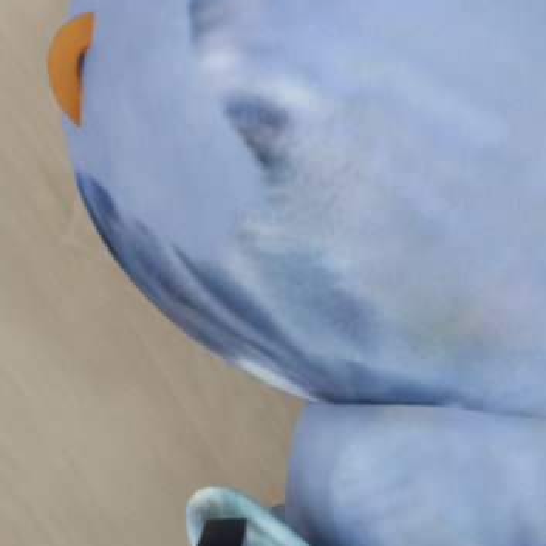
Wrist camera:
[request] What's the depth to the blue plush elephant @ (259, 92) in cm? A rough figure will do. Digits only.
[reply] 16
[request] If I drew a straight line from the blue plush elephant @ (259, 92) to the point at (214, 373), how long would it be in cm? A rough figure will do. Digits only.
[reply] 15
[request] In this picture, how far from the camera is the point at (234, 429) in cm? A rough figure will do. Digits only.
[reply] 30
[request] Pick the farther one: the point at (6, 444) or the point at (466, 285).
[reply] point at (6, 444)
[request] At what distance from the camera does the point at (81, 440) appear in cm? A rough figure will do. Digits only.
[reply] 30
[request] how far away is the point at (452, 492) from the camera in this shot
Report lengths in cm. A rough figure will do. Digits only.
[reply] 19
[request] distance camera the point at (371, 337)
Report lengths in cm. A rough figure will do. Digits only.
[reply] 18
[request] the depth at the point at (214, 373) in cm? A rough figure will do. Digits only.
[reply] 30
